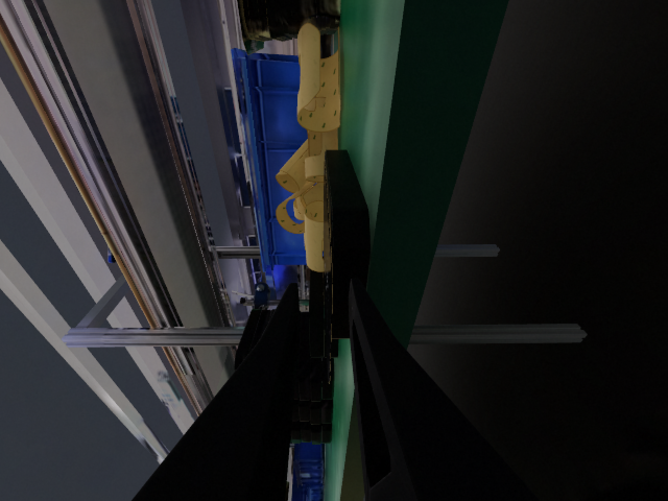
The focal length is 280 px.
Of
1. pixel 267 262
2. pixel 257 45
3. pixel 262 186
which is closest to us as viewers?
pixel 257 45

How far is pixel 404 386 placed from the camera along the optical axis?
0.200ft

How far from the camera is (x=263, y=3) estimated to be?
27.7cm

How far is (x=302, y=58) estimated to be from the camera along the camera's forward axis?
281 millimetres

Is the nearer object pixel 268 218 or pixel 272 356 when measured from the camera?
pixel 272 356

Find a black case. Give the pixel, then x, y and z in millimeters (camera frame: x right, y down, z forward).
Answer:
(318, 290), at (-20, 53, 362)

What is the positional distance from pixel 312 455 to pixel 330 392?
1.399 m

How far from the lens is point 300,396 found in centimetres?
46.7

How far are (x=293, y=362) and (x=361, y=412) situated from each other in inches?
1.09

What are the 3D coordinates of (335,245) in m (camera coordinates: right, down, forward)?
(0.001, -0.002, 0.130)

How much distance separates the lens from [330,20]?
0.289 meters

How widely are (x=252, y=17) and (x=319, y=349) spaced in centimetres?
38.2

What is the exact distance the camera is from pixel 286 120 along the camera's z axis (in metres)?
0.527

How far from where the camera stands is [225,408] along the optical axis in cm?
5.7

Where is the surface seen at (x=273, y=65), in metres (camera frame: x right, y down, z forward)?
(-0.106, -0.324, 0.480)

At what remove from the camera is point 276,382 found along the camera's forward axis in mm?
64

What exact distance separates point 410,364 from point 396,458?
2.0cm

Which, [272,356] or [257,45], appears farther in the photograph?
[257,45]
